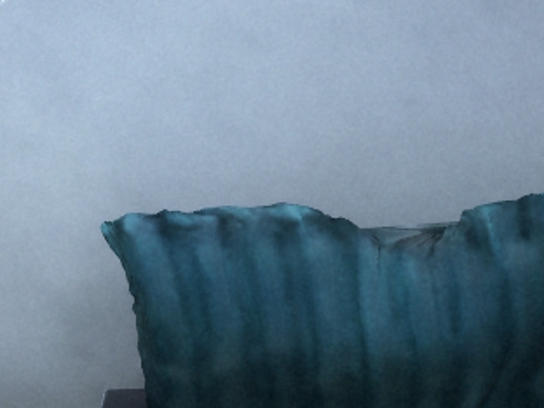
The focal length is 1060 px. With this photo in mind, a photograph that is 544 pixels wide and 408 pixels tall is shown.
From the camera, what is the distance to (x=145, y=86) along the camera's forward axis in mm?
169

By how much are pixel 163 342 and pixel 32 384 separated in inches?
2.95

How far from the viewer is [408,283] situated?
13.1cm

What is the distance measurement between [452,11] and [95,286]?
7.7cm

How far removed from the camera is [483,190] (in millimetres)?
183

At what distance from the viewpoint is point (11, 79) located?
16.7cm

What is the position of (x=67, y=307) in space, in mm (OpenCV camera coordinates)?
(-37, 19, 189)

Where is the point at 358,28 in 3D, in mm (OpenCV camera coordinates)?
(14, -28, 167)

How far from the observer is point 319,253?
0.129 metres

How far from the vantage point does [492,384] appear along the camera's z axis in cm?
13.9

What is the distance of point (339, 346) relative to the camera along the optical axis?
0.425 ft

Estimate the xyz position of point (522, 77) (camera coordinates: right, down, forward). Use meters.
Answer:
(0.040, -0.020, 0.173)

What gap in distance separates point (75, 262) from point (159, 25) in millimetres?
46

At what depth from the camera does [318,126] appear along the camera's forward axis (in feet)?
0.574

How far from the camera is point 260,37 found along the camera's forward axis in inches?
6.57

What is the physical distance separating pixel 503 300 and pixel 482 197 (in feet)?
0.179
